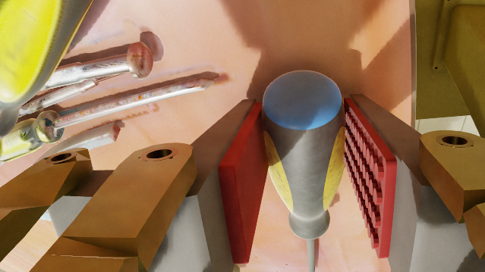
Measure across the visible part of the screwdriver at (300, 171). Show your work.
Real size ~ 2.5 cm
Opposite edges: (270, 175), (343, 167)
Size in the image = sqrt((343 - 270)**2 + (175 - 167)**2) = 73 px
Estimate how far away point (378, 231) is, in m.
0.06
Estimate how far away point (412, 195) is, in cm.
4.7
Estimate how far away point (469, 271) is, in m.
0.05
